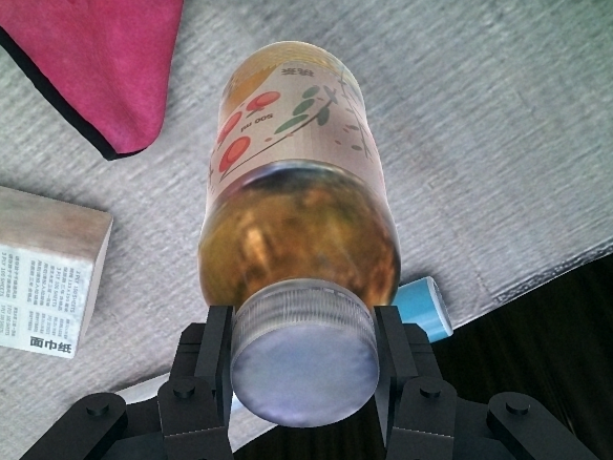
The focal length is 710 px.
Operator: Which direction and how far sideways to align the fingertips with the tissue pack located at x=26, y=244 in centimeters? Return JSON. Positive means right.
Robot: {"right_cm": -15.8}
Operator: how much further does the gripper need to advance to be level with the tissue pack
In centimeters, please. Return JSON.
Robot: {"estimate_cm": 20.8}
